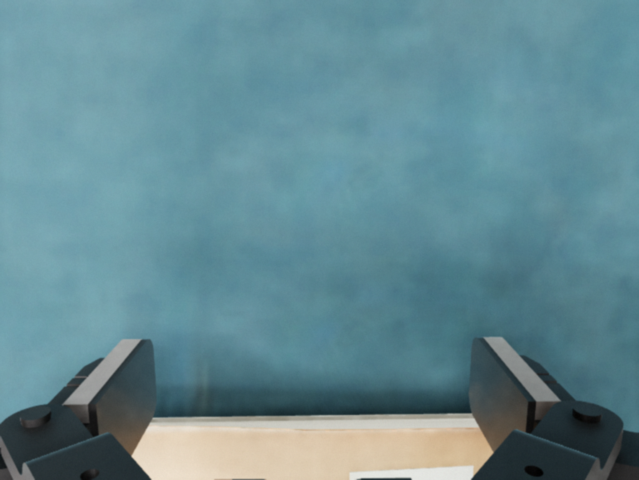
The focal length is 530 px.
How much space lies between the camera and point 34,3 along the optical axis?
14.8 cm

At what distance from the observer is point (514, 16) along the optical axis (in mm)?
149

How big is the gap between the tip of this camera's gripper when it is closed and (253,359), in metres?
0.03

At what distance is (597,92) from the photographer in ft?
0.50

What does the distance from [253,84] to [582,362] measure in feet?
0.44

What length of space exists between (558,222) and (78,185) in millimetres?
145

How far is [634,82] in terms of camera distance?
15.3 cm

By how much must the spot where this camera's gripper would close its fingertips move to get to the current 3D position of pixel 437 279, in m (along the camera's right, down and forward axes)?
(0.038, -0.022, 0.015)

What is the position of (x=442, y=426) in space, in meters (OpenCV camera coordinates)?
(0.039, 0.059, 0.167)

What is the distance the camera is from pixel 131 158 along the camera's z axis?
156mm

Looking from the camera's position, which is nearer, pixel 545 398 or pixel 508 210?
pixel 545 398

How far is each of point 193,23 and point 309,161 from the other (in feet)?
0.17

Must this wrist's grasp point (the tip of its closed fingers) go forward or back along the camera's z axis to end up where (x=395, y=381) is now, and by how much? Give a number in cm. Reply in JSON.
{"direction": "forward", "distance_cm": 2.1}

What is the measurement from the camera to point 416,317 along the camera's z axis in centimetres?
16.6

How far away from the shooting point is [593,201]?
0.16 meters

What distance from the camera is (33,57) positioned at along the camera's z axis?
150mm

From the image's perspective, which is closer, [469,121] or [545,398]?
[545,398]

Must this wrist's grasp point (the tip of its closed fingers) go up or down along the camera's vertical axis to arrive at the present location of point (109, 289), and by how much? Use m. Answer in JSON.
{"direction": "up", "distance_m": 0.019}

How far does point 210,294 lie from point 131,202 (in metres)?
0.04

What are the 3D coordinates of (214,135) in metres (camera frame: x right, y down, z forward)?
(-0.031, -0.031, 0.155)

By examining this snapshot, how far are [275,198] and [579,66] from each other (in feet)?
0.31

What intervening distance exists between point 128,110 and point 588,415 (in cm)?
13.7

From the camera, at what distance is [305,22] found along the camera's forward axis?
14.9 centimetres

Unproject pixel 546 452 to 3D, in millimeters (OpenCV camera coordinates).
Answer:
(33, 31, 78)

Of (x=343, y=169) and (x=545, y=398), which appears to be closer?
(x=545, y=398)
